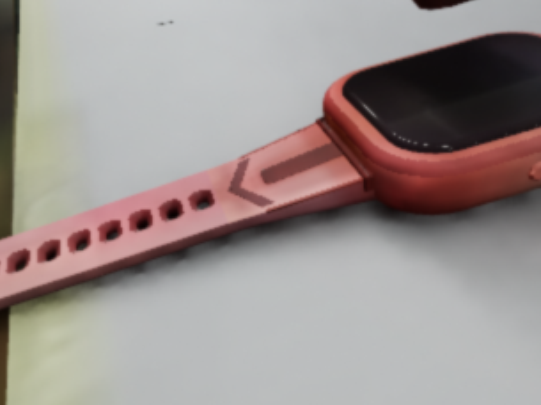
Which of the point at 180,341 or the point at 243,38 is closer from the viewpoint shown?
the point at 180,341

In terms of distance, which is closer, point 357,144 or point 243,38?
point 357,144

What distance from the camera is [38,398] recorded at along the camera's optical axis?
0.269 ft

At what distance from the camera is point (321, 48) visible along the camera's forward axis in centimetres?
17.5

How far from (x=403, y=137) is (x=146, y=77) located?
0.103m

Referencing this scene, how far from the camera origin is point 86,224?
0.359ft

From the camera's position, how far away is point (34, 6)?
0.875 feet

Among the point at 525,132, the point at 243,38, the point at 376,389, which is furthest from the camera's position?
the point at 243,38

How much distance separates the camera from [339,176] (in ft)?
0.345

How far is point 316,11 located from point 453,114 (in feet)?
0.363

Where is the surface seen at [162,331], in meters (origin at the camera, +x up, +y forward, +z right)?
(-0.022, 0.090, -0.018)

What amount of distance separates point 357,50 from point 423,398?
0.387 feet

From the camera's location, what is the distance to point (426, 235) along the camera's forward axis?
0.102m

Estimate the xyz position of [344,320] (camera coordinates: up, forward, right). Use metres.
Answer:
(-0.019, 0.088, 0.012)

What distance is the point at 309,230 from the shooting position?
0.352ft

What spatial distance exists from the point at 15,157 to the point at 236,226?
0.084m

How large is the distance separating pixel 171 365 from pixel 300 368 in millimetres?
20

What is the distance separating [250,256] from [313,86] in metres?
0.069

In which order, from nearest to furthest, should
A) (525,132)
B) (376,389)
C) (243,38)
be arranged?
1. (376,389)
2. (525,132)
3. (243,38)

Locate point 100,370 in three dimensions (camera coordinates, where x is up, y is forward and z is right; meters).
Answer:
(-0.027, 0.085, -0.027)

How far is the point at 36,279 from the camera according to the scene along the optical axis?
0.322ft

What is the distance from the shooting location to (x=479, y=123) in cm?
10.1

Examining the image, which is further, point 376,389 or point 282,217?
point 282,217
